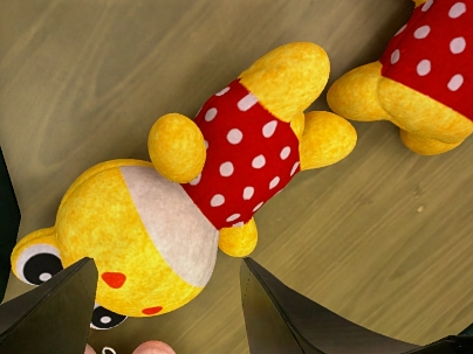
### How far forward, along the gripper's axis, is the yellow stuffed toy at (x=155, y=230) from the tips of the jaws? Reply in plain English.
The along-axis distance from the fingertips to the yellow stuffed toy at (x=155, y=230) works out to 4.7 cm.

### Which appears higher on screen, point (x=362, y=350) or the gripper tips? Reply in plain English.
In the photo, the gripper tips appear higher than point (x=362, y=350).

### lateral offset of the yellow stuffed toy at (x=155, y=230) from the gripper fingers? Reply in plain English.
Measured left/right from the fingertips, the yellow stuffed toy at (x=155, y=230) sits 0.9 cm left.

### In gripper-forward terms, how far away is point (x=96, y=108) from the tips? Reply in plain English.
Ignoring sideways offset, point (x=96, y=108) is ahead of the fingertips along the gripper's pointing direction by 13.7 cm.

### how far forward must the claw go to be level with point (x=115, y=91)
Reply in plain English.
Along the tool axis, point (x=115, y=91) sits beyond the tool tip by 14.3 cm.

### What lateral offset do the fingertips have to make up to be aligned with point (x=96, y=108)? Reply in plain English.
The side offset from the fingertips to point (x=96, y=108) works out to 5.0 cm left.

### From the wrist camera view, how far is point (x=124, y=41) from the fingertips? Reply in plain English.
The separation between the fingertips and point (x=124, y=41) measures 16.0 cm.

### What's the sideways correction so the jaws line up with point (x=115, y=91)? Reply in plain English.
In the left-right direction, point (x=115, y=91) is displaced from the claw by 3.7 cm left.

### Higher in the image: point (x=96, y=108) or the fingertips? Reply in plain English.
In the image, point (x=96, y=108) appears higher than the fingertips.

